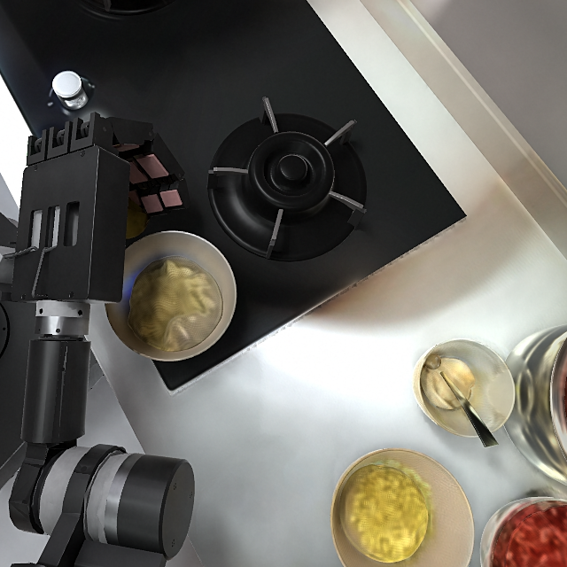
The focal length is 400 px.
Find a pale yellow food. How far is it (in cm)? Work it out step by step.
Pixel: (190, 301)
Edges: (153, 347), (195, 263)
Span in pixels = √((195 − 153)² + (347 − 263)²) = 94 px
True span ≈ 11.2 cm
Distance = focal length × true span ÷ span in pixels = 400 × 11.2 ÷ 94 = 47.7 cm
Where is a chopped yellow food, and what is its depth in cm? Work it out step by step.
Pixel: (394, 515)
Edges: (339, 513), (427, 513)
Span in pixels = 427 − 339 = 88 px
True span ≈ 9.2 cm
Distance = focal length × true span ÷ span in pixels = 400 × 9.2 ÷ 88 = 41.8 cm
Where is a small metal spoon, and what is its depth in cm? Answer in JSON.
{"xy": [469, 410], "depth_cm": 43.3}
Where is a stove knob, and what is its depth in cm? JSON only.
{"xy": [67, 81], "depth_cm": 52.9}
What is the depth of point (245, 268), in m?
0.507
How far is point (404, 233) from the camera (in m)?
0.516
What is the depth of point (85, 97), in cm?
54.8
